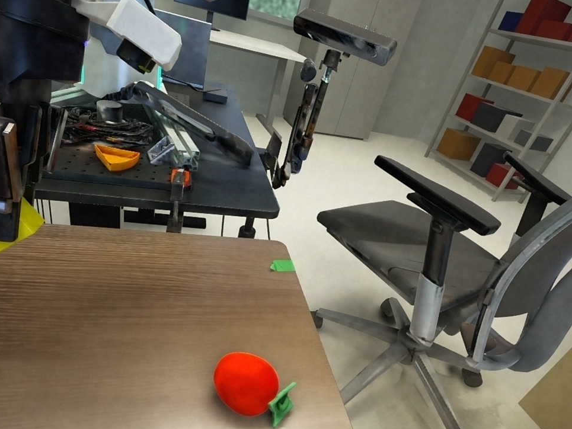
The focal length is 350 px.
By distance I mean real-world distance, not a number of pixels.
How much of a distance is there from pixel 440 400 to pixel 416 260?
44.1cm

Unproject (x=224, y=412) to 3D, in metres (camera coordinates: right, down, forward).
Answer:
(-0.052, 0.170, 0.295)

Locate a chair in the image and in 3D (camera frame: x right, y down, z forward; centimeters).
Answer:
[537,249], at (48.0, 6.7, 65.7)

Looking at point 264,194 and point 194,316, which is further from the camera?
point 264,194

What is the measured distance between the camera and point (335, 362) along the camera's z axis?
4.051ft

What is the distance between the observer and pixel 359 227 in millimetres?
1073

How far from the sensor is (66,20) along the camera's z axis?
0.748 ft

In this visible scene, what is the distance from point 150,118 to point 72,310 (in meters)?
0.566

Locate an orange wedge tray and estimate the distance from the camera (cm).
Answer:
(118,163), 55.9 cm

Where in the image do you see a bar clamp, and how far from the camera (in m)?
(175, 220), 0.546 m

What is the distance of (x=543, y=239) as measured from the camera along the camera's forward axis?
64.0 cm

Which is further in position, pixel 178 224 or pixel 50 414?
pixel 178 224

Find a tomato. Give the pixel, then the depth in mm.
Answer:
(256,377), 284 mm

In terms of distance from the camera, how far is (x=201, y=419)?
28.6 centimetres

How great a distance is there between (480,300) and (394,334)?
47.4cm

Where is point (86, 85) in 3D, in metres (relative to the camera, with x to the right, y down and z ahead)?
(-0.406, -0.263, 0.707)

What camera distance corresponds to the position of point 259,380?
0.284 meters

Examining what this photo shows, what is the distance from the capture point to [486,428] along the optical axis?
3.808ft

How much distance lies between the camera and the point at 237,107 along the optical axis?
3.774ft

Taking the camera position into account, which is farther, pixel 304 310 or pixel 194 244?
pixel 194 244

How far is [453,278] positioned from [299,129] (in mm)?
608
